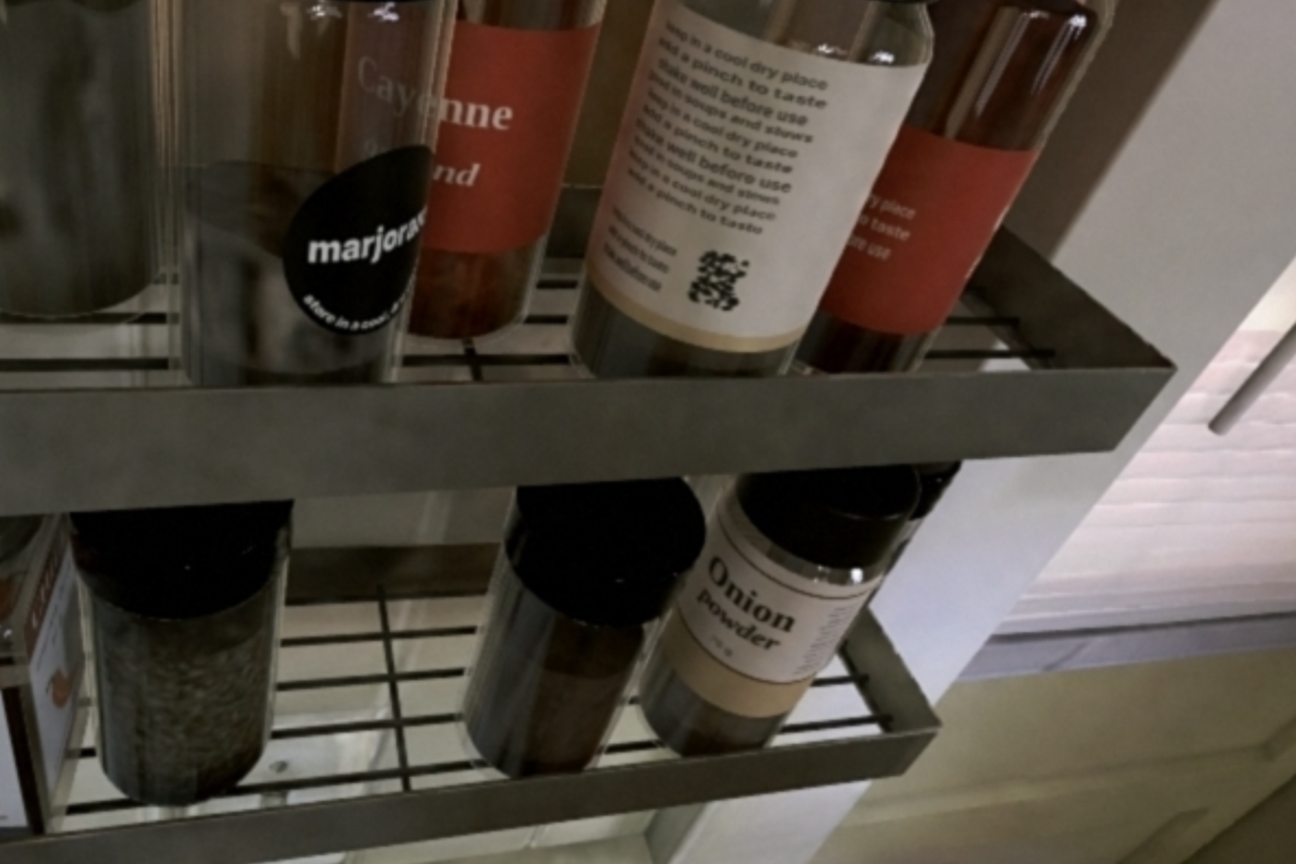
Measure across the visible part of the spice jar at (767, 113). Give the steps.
Physical size ≈ 4.3 cm
Edges: (636, 70), (886, 153)
Size in the image = √((886 - 636)² + (153 - 70)²) = 263 px
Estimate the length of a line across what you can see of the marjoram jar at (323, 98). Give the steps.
Physical size ≈ 3.9 cm
Edges: (159, 101), (442, 96)
Size in the image = √((442 - 159)² + (101 - 96)²) = 283 px
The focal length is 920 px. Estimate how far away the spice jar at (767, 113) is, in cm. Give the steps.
Depth = focal length × physical size / size in the image = 920 × 4.3 / 263 = 15.0 cm
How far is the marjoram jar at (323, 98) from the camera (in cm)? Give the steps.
Depth = focal length × physical size / size in the image = 920 × 3.9 / 283 = 12.7 cm
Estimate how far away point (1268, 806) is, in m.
1.053
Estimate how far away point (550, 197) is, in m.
0.177
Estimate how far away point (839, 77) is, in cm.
13.7
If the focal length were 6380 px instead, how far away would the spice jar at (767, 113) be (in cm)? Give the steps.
Depth = focal length × physical size / size in the image = 6380 × 4.3 / 263 = 104.3 cm
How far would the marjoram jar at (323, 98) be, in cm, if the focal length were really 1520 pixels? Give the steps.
Depth = focal length × physical size / size in the image = 1520 × 3.9 / 283 = 20.9 cm
